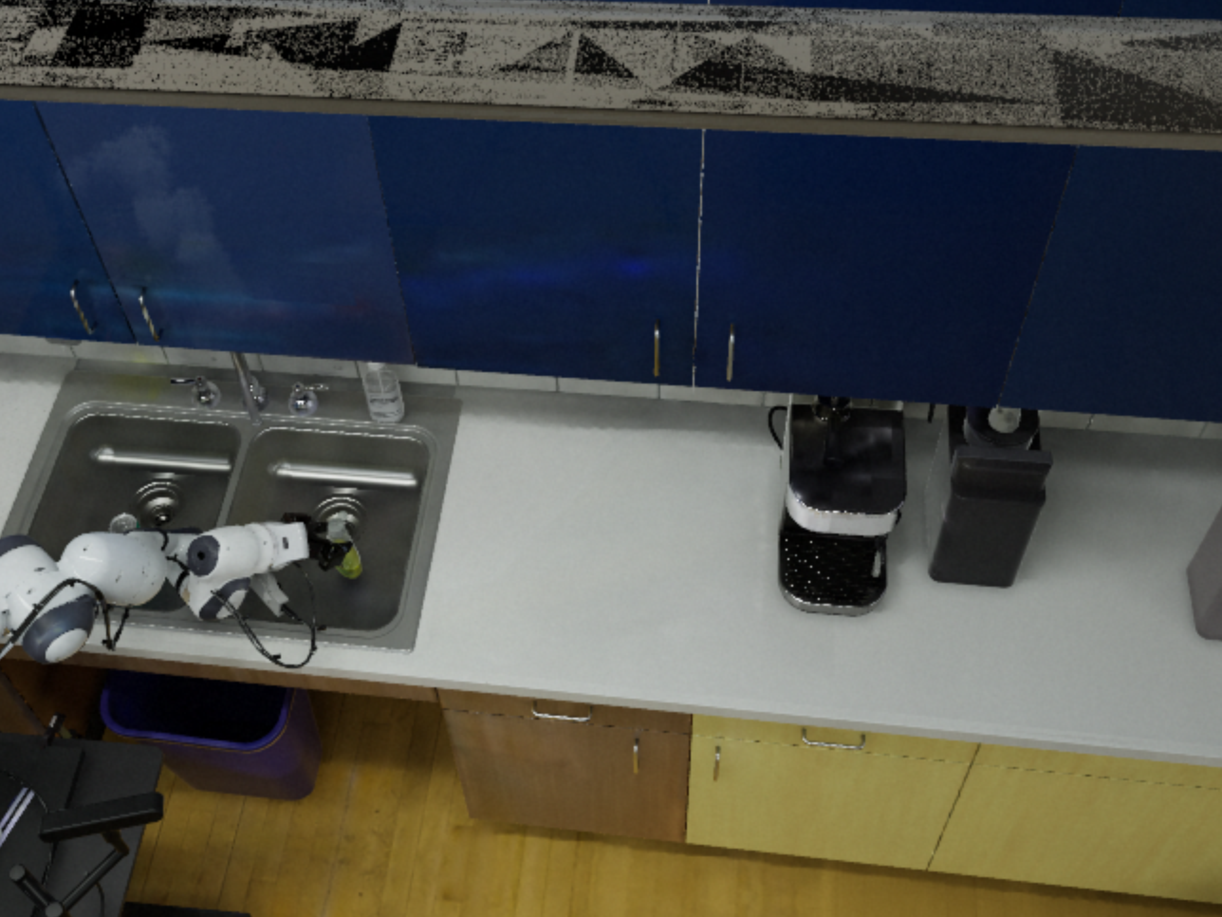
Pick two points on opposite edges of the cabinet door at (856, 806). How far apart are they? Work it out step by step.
Actual span ≈ 49.1 cm
Edge pixels: (688, 789), (948, 816)
Span in pixels = √((948 - 688)² + (816 - 789)²) = 261 px
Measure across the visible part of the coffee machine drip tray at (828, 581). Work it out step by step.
Actual span ≈ 19.0 cm
Edge pixels: (778, 572), (887, 580)
Span in pixels = √((887 - 778)² + (580 - 572)²) = 109 px
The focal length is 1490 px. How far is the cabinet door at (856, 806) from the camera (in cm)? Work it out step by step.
Depth = focal length × actual span / span in pixels = 1490 × 49.1 / 261 = 280.3 cm
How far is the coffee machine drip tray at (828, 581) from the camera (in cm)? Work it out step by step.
Depth = focal length × actual span / span in pixels = 1490 × 19.0 / 109 = 259.7 cm
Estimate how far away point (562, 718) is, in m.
2.667
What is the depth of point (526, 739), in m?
2.833
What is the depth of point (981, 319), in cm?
206.1
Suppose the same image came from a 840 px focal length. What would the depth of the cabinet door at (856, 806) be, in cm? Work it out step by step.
Depth = focal length × actual span / span in pixels = 840 × 49.1 / 261 = 158.0 cm
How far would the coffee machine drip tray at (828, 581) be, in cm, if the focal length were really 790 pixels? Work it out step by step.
Depth = focal length × actual span / span in pixels = 790 × 19.0 / 109 = 137.7 cm
